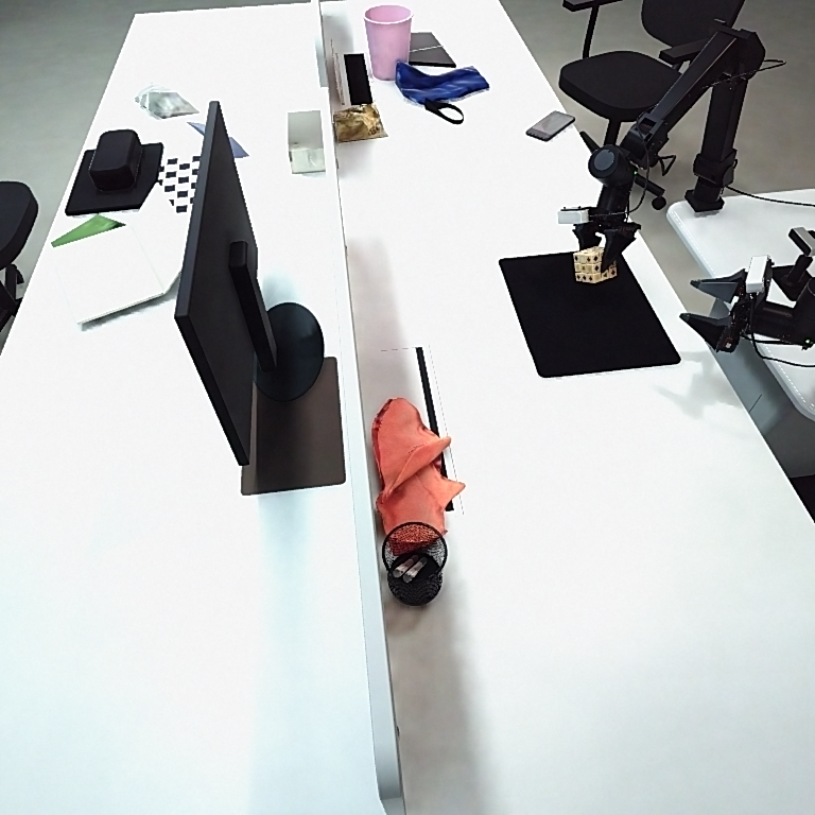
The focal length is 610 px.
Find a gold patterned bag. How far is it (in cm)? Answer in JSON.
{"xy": [365, 119], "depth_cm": 168.6}
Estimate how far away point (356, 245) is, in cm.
142.2
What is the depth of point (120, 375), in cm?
118.1
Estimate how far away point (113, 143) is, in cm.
159.2
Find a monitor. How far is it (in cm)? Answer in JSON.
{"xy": [221, 345], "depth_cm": 86.8}
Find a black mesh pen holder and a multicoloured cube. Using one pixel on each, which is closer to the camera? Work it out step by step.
Black mesh pen holder: at (416, 596), depth ≈ 89.5 cm
Multicoloured cube: at (589, 260), depth ≈ 119.4 cm
Compare the depths: 89.5 < 119.4
Closer: black mesh pen holder
